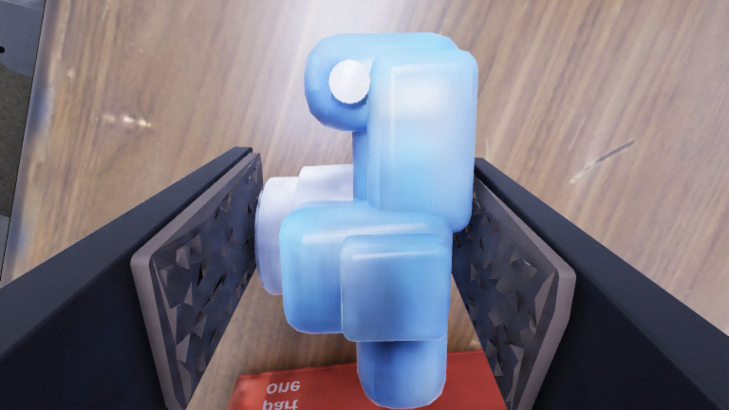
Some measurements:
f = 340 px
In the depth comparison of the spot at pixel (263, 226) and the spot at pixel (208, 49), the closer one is the spot at pixel (263, 226).
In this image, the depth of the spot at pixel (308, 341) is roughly 0.197 metres.
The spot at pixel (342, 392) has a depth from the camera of 0.181 metres.
